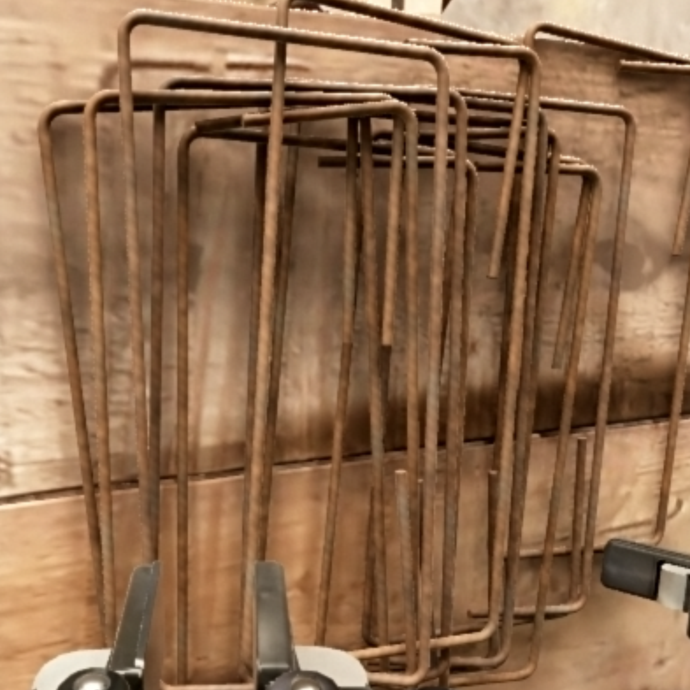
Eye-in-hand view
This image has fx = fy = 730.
Input: How far back from the lens is the rusty stirrup near (143, 16)? [inches] Roughly is fine. Number only.
Output: 9
Input: camera to the spot at (643, 176) longer than camera to the spot at (246, 466)?
Output: Yes
Input: How far back from the lens is the spot at (255, 446)? [inches] Roughly is fine. Number only.
Output: 9
Input: Measure how far the spot at (643, 176) and the rusty stirrup near (143, 16) are from each other. [inches] Roughly is fine. Number only.
Output: 9
Input: How far into the scene is the spot at (355, 615), counting from the camera? [inches] Roughly is fine. Number only.
Output: 11
